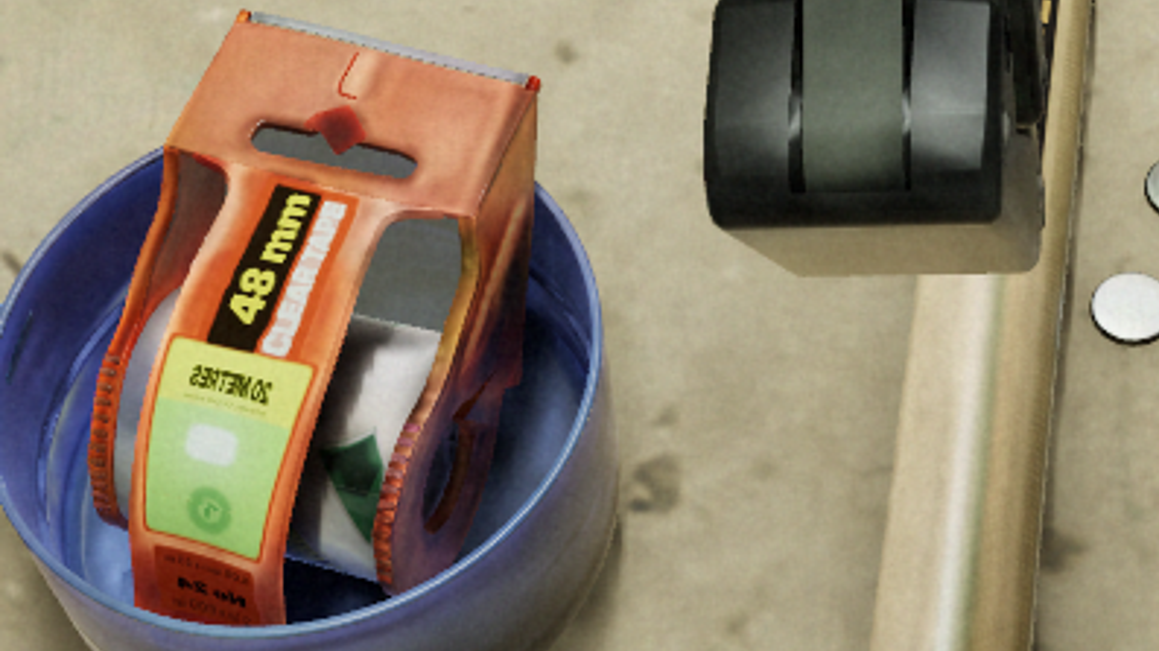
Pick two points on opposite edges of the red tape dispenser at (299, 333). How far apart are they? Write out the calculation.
Actual size ≈ 7.0 cm
Edge pixels: (128, 292), (511, 385)
Size in pixels = √((511 − 128)² + (385 − 292)²) = 394 px
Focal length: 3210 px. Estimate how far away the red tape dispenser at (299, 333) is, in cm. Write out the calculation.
Depth = focal length × actual size ÷ size in pixels = 3210 × 7.0 ÷ 394 = 57.0 cm
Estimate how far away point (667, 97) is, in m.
0.637
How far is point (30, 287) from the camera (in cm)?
56.3
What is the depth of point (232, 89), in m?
0.556
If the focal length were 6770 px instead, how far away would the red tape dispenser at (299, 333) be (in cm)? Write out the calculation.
Depth = focal length × actual size ÷ size in pixels = 6770 × 7.0 ÷ 394 = 120.3 cm
